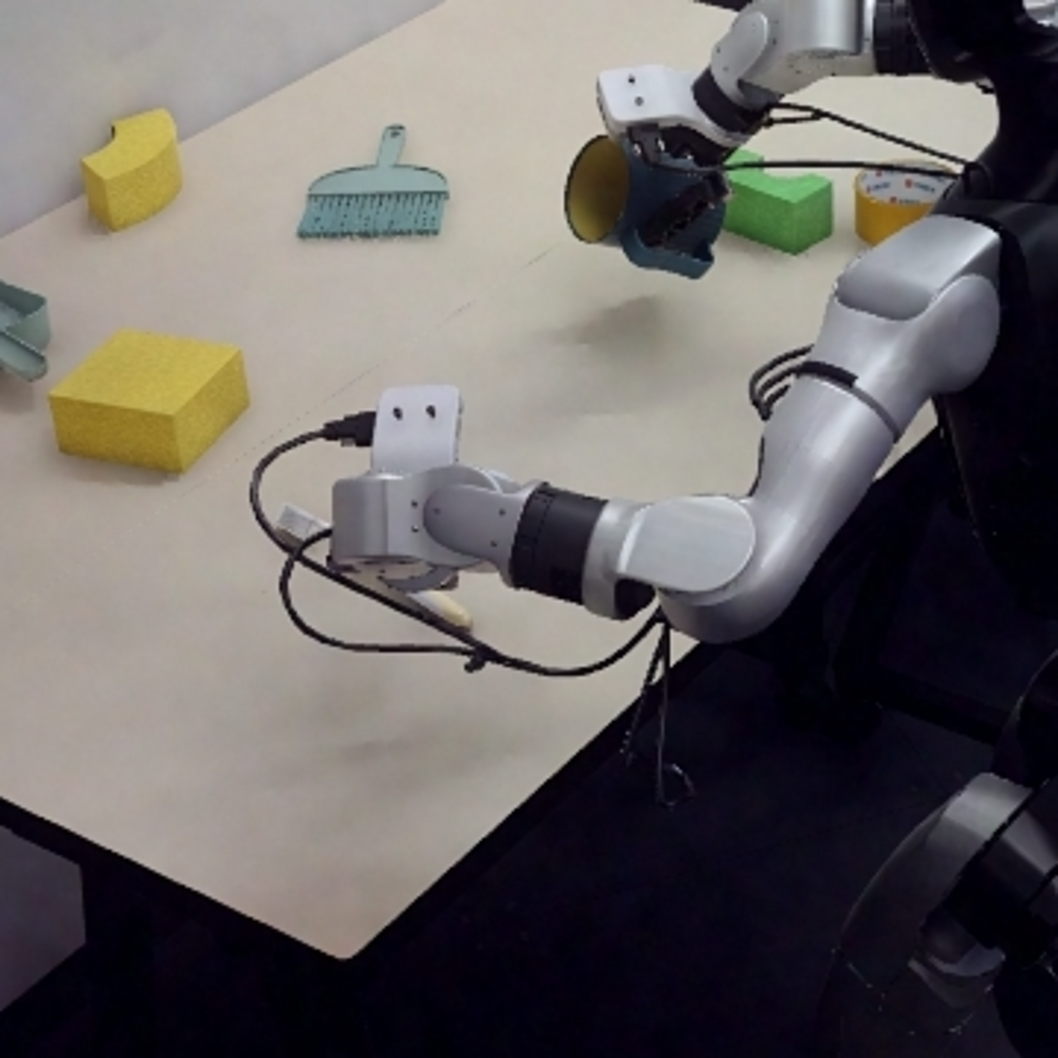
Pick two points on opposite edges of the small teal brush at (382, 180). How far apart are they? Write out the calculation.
Physical size ≈ 11.1 cm
Edges: (315, 180), (445, 180)
Apparent size = 445 − 315 = 130 px
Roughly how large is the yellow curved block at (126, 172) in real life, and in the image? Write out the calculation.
Physical size ≈ 8.4 cm
Edges: (85, 181), (181, 161)
Apparent size = √((181 − 85)² + (181 − 161)²) = 98 px
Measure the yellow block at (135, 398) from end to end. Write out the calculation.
Physical size ≈ 13.0 cm
Edges: (55, 386), (240, 414)
Apparent size = √((240 − 55)² + (414 − 386)²) = 187 px
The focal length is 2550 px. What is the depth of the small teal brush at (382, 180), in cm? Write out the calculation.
Depth = focal length × physical size / apparent size = 2550 × 11.1 / 130 = 217.7 cm
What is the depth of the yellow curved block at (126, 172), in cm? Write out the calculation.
Depth = focal length × physical size / apparent size = 2550 × 8.4 / 98 = 218.6 cm
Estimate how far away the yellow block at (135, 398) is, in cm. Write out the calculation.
Depth = focal length × physical size / apparent size = 2550 × 13.0 / 187 = 177.3 cm
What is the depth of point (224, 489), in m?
1.776
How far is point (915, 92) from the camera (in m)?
2.299
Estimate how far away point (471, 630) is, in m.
1.632
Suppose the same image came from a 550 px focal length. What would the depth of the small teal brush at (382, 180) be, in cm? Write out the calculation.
Depth = focal length × physical size / apparent size = 550 × 11.1 / 130 = 47.0 cm
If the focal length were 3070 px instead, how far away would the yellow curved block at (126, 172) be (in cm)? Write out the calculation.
Depth = focal length × physical size / apparent size = 3070 × 8.4 / 98 = 263.1 cm
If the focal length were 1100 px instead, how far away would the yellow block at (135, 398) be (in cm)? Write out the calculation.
Depth = focal length × physical size / apparent size = 1100 × 13.0 / 187 = 76.5 cm
